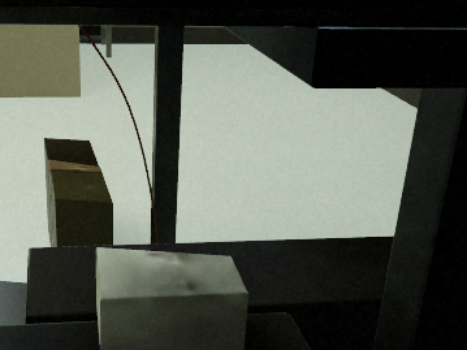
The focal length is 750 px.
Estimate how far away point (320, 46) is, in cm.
33.2
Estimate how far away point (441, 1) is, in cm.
33.9
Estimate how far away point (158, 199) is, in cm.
158.5
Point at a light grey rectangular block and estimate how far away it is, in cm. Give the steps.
Position in the image: (159, 312)
Opposite edges: (96, 305), (248, 305)
Size in the image = 248 − 96 = 152 px
Real size ≈ 10.9 cm
Distance from the camera = focal length × real size ÷ size in the image = 750 × 10.9 ÷ 152 = 53.8 cm
